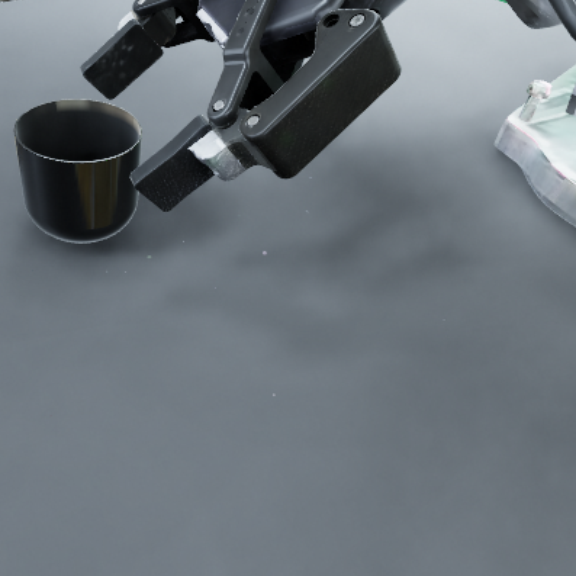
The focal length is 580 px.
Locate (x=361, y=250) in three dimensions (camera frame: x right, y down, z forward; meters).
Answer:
(0.037, -0.020, 0.302)

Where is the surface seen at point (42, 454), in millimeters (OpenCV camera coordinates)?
(-82, 55, 190)

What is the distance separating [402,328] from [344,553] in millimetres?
105

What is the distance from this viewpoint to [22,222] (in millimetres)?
266

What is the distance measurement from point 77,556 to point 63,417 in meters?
0.048

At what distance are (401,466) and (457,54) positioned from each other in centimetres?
43.5

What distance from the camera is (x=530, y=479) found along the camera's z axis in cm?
22.6

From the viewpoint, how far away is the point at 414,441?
0.743 feet

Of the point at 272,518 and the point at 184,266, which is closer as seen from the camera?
the point at 272,518

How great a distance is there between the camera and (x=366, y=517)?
20.1 cm

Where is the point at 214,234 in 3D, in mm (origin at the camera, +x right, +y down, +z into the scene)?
(-37, -27, 288)

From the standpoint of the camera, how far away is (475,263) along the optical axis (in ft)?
1.026

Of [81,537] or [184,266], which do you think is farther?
[184,266]

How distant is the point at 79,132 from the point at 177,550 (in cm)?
18.7

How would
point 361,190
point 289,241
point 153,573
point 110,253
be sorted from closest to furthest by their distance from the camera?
point 153,573 < point 110,253 < point 289,241 < point 361,190

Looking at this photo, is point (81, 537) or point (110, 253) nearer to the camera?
point (81, 537)

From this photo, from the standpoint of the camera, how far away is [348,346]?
0.254 meters

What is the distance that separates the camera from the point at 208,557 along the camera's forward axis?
0.592 feet

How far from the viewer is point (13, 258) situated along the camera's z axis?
0.816 ft

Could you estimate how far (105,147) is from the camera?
27.1 cm

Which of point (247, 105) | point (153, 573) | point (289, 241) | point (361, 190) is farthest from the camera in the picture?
point (361, 190)

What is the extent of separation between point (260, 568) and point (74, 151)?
198 mm

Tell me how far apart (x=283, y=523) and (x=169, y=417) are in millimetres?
53
